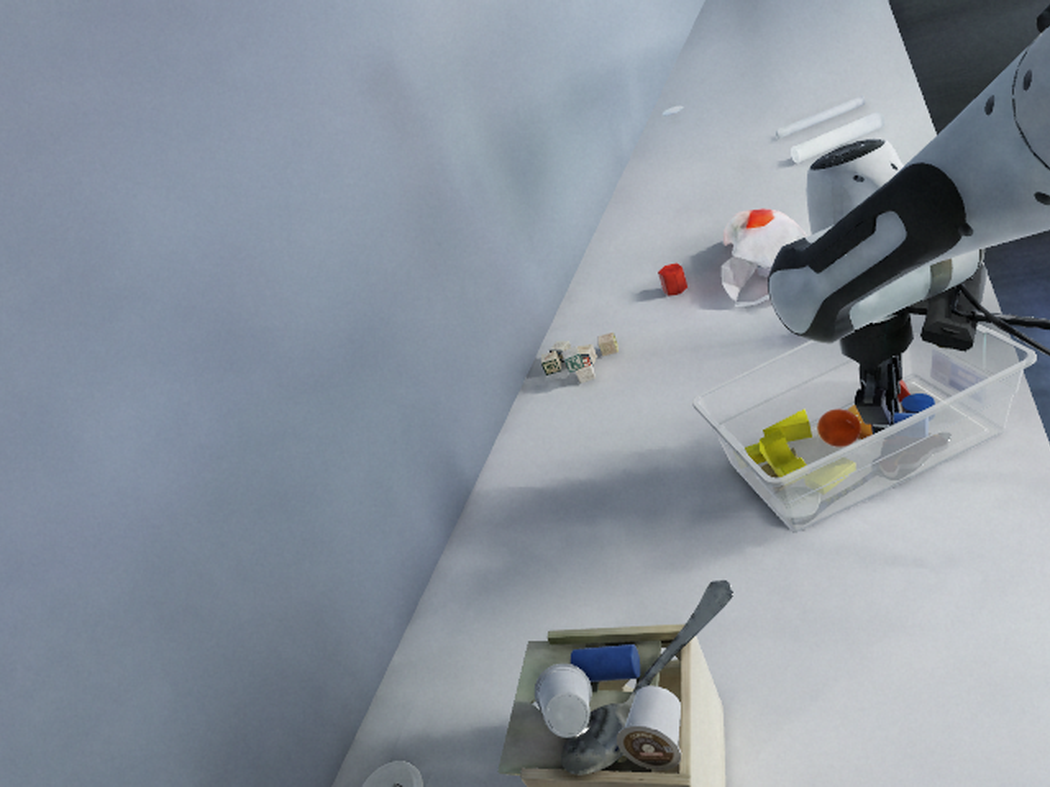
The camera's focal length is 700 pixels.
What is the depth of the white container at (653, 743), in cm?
55.5
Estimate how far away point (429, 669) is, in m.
0.875
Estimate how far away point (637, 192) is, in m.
1.879
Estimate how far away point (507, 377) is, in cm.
127.4
